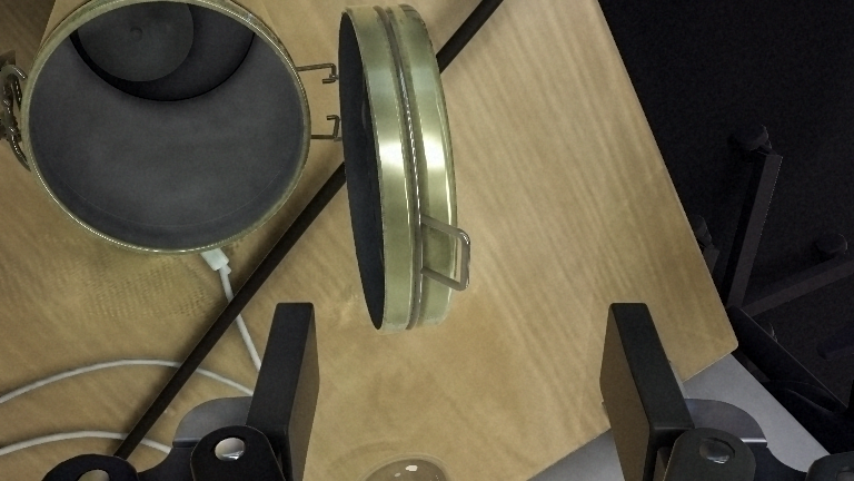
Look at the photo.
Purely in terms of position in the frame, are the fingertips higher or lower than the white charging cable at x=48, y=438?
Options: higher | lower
higher
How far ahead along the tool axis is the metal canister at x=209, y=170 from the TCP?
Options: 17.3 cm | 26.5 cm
17.3 cm
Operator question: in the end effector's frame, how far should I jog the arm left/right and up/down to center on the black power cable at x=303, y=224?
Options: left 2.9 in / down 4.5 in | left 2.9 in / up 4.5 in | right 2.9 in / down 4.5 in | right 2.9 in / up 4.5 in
left 2.9 in / down 4.5 in
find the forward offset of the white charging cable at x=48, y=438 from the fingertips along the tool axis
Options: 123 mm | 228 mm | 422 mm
228 mm
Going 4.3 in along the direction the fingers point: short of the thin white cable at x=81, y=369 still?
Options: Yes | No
Yes
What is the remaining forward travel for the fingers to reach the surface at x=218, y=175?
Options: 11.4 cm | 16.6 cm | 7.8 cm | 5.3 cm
16.6 cm
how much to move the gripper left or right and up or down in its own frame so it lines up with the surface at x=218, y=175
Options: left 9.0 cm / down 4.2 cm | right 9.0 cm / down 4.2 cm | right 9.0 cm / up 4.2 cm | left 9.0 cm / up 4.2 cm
left 9.0 cm / down 4.2 cm
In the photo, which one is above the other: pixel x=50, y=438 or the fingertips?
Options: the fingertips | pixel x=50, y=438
the fingertips
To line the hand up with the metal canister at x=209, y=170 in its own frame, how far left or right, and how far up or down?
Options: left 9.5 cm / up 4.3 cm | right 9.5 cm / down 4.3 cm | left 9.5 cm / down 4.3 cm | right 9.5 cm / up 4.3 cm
left 9.5 cm / down 4.3 cm
